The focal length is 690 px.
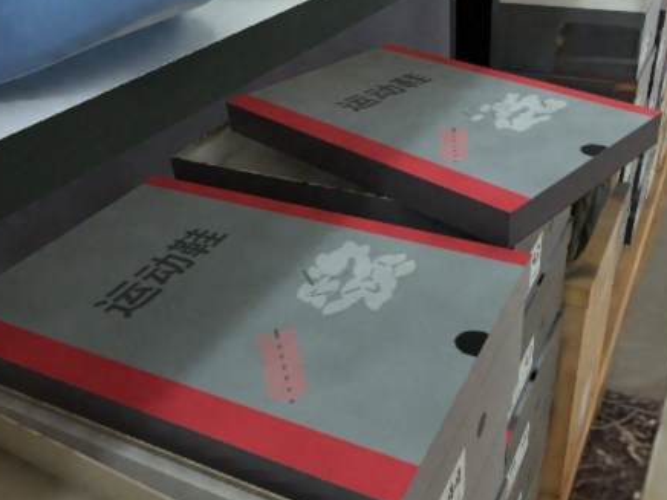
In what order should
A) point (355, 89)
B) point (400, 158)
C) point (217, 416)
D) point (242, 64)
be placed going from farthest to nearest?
point (355, 89) → point (400, 158) → point (217, 416) → point (242, 64)

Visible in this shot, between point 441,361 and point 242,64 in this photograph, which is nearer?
point 242,64

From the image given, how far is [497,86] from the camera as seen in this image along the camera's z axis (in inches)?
25.99

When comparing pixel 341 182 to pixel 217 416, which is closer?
pixel 217 416

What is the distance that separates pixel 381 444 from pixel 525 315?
0.971 ft

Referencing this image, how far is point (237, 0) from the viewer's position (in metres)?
0.267

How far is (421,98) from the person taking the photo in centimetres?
64.8

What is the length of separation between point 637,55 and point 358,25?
0.660 metres

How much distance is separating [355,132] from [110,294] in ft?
0.799

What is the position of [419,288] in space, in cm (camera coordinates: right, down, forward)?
(5.6, 2.5, 44.5)

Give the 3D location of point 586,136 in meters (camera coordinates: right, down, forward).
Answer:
(0.207, -0.093, 0.551)

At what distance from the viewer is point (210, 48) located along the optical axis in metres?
0.222

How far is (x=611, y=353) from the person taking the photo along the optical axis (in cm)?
134.6

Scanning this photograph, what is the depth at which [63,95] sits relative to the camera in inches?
7.50

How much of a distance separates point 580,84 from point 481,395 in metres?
0.838

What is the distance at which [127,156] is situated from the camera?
1030 millimetres

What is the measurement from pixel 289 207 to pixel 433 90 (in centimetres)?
21.0

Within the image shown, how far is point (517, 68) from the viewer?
1191mm

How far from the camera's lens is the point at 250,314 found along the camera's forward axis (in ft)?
1.441

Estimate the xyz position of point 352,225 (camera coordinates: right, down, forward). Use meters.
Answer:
(0.015, -0.018, 0.518)

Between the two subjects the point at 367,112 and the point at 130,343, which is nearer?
the point at 130,343

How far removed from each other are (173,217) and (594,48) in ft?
2.767

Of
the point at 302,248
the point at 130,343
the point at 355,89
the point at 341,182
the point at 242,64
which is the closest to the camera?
the point at 242,64
